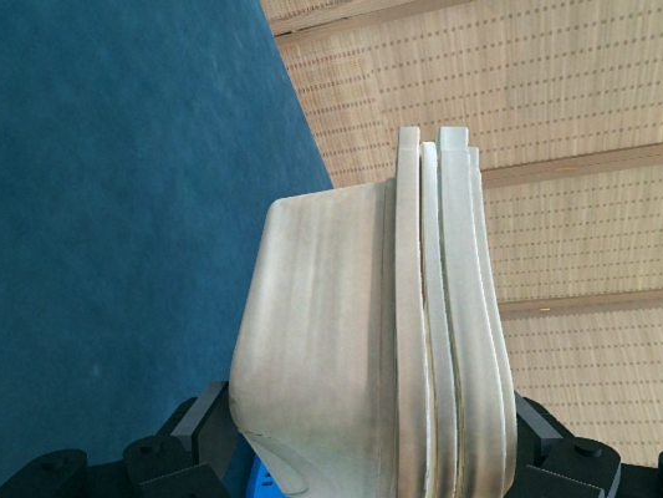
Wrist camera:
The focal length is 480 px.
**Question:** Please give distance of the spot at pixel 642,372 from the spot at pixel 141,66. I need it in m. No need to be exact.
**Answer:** about 1.62 m

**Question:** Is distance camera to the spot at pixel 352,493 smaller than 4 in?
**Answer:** nope

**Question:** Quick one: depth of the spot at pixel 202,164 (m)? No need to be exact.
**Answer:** about 0.37 m

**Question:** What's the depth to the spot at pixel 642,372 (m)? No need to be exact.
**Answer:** about 1.43 m

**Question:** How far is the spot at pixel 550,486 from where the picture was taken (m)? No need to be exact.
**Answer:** about 0.08 m

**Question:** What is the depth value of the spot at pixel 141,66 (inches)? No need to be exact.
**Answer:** about 12 in

